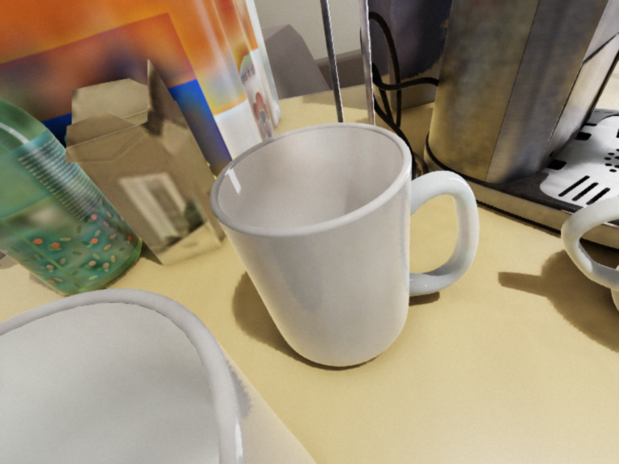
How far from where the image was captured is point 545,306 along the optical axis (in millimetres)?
160

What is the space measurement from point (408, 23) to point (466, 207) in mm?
323

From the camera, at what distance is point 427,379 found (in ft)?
0.48

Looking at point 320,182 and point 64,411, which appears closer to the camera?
point 64,411

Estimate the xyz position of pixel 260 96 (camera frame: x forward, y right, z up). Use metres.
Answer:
(0.374, -0.066, 0.185)

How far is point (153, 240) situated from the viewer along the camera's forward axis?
241mm

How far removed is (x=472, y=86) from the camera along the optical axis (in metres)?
0.19

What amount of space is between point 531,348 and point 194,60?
298 mm

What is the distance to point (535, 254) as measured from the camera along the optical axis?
0.19 m

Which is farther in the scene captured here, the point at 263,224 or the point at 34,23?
the point at 34,23

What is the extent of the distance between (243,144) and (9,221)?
18.5 cm

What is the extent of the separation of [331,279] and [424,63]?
38.6cm

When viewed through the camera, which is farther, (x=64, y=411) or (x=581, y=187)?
(x=581, y=187)

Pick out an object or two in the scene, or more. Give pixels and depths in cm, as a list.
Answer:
- small cardboard box (127, 161): 19.6 cm
- metal paper towel holder (363, 9): 19.4 cm
- white mug (306, 220): 18.5 cm

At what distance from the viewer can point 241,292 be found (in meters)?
0.22

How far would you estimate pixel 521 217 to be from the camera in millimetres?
207

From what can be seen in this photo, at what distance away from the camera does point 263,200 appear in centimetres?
15.6

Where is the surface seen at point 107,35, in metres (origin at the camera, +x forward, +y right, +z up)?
(0.196, -0.144, 0.141)
